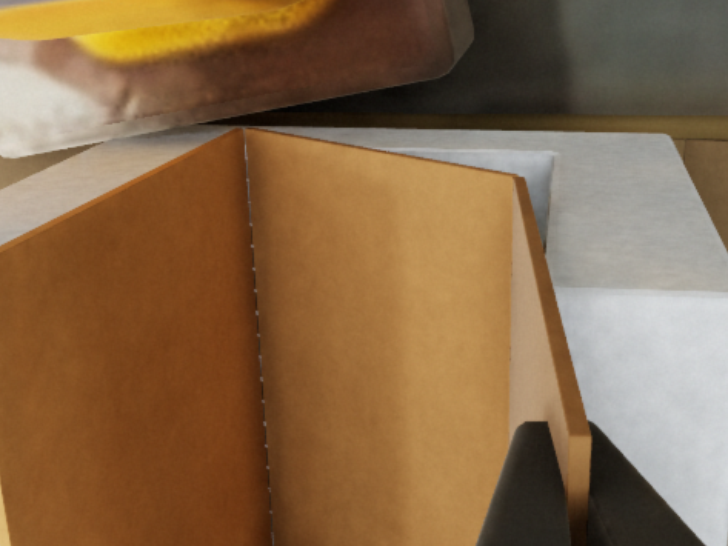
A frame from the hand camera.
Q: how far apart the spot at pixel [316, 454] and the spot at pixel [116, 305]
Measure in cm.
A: 7.6 cm.
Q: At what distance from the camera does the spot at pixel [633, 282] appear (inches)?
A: 5.6 in.
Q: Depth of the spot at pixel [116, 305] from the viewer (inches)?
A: 7.0 in.
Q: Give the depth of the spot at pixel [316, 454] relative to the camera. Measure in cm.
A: 24.0 cm.
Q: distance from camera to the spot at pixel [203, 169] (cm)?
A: 21.0 cm.
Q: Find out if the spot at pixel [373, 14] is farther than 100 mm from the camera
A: Yes.
